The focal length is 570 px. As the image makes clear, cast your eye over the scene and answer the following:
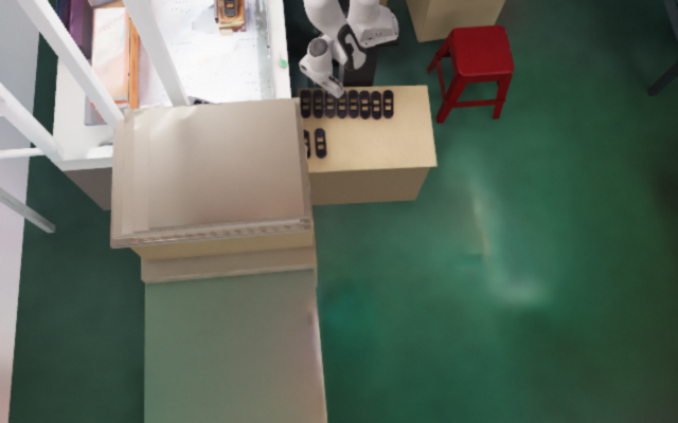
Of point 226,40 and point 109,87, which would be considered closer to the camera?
point 109,87

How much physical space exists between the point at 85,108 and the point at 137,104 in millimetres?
186

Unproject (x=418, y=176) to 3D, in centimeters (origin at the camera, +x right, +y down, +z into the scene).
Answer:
(35.9, -15.9, 255.8)

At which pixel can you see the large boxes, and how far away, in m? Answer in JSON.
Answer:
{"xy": [296, 257], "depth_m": 1.939}

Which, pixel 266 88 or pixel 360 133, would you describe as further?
pixel 360 133

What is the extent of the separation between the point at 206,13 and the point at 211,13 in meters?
0.021

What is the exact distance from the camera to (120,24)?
80.60 inches

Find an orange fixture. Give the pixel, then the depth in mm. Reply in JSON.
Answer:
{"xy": [231, 26], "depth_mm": 2171}

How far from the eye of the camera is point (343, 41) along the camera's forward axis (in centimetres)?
193.6

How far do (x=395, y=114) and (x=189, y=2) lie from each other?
3.143ft

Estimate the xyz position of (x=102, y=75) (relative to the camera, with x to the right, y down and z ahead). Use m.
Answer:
(-0.821, -0.472, 1.977)

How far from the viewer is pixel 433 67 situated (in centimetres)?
301.5

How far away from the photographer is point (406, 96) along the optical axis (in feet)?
8.251

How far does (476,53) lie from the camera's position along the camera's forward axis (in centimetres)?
268.4

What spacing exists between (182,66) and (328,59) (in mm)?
558

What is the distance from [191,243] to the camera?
1.787 m

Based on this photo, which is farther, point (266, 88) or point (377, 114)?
point (377, 114)

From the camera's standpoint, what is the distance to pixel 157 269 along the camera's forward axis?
6.263 feet

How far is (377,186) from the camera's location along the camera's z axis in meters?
2.649
